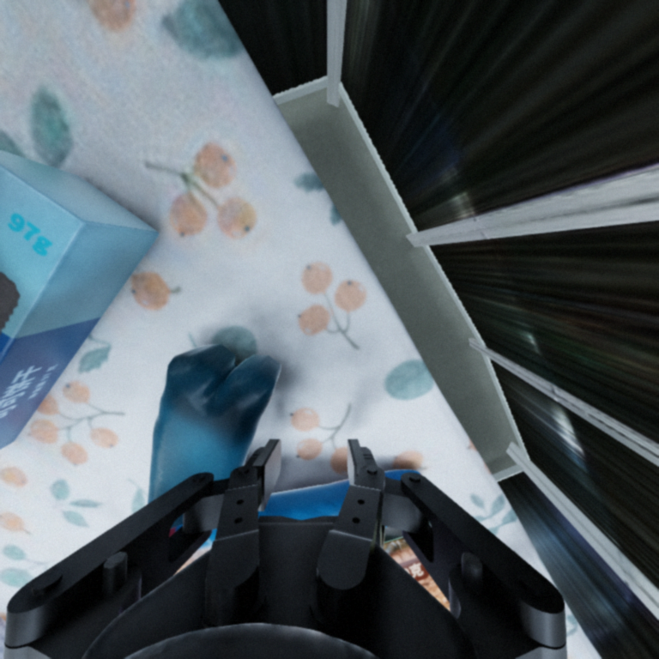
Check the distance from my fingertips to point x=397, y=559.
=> 13.3 centimetres.
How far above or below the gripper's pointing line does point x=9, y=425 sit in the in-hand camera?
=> Up: 1.8 centimetres.
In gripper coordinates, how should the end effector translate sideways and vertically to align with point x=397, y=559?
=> Right: 6.7 centimetres, then down: 10.5 centimetres.
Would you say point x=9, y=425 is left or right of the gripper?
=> Left.
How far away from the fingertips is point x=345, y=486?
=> 3.8 centimetres.
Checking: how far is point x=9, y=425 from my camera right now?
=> 15.8 centimetres.
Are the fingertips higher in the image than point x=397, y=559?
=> Yes.
